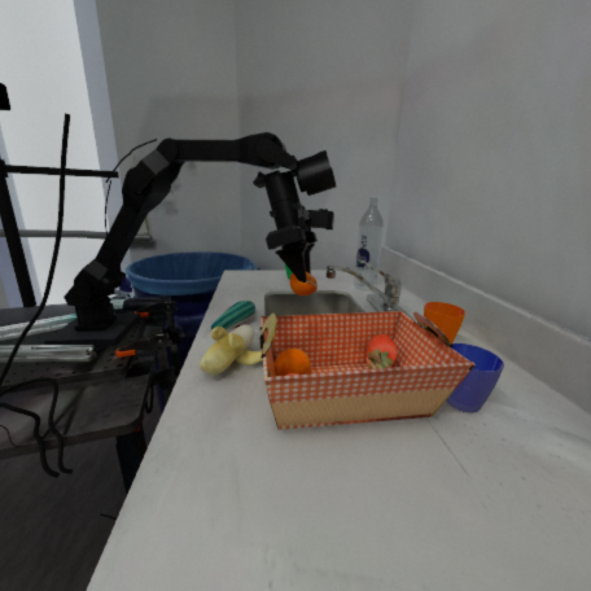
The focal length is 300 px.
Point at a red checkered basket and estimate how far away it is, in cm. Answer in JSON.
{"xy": [340, 395], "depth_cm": 37.3}
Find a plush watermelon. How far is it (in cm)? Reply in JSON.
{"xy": [228, 320], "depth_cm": 66.0}
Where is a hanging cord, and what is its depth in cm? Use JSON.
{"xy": [36, 419], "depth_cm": 43.1}
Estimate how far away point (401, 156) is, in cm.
106.3
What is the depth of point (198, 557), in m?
0.255
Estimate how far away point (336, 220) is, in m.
1.318
